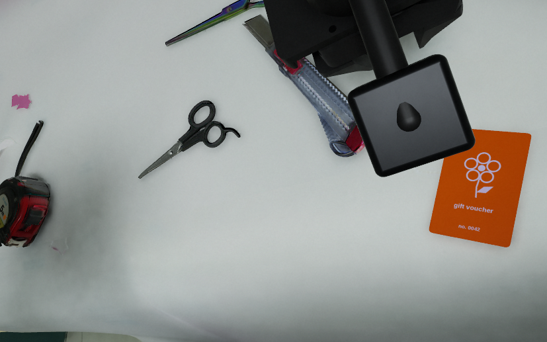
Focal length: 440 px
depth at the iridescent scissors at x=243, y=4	48.2 centimetres.
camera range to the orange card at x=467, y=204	34.9 centimetres.
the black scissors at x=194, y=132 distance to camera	47.0 centimetres.
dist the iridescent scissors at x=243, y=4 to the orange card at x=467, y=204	30.3 centimetres.
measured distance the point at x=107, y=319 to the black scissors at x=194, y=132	26.3 centimetres.
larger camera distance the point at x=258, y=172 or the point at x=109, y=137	The point at x=109, y=137.
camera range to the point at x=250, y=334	51.2 centimetres.
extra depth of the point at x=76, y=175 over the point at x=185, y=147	7.1 centimetres.
